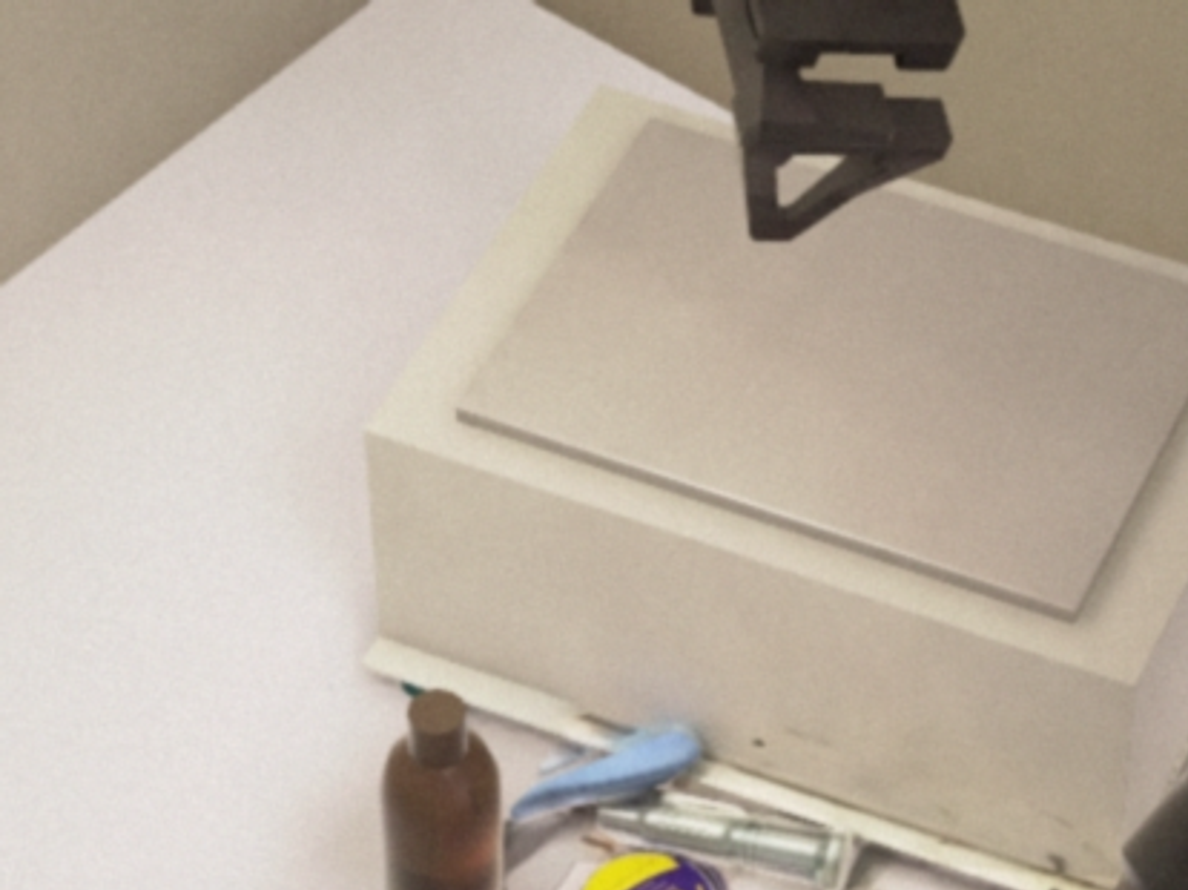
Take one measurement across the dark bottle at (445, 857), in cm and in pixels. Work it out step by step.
Physical span ≈ 4.1 cm
Opposite edges: (382, 860), (502, 856)
Apparent span = √((502 - 382)² + (860 - 856)²) = 120 px
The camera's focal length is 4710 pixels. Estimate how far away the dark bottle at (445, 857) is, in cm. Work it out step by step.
Depth = focal length · physical span / apparent span = 4710 · 4.1 / 120 = 160.9 cm
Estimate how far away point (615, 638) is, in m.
1.736
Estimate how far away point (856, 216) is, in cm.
176.9
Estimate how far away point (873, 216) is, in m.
1.769
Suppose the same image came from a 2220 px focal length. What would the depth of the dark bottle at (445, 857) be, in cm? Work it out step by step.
Depth = focal length · physical span / apparent span = 2220 · 4.1 / 120 = 75.8 cm
